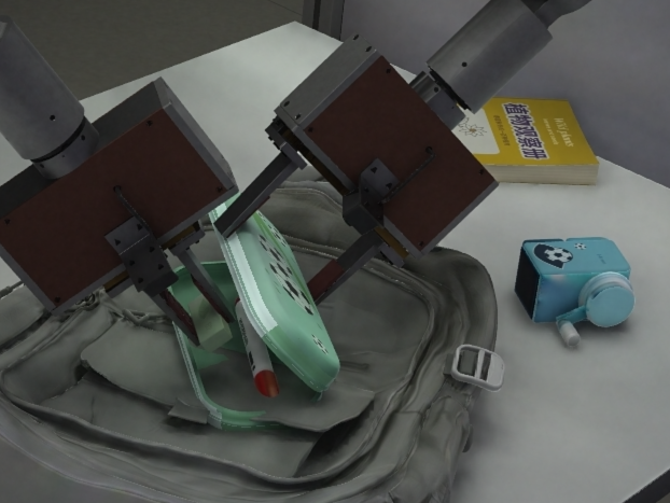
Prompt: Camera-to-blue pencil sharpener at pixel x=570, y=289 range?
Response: I'd say 1.64 m.

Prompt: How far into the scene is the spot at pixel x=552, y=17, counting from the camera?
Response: The depth is 1.49 m.

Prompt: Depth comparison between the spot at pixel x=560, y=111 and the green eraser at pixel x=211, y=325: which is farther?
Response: The spot at pixel x=560, y=111, it's more distant.

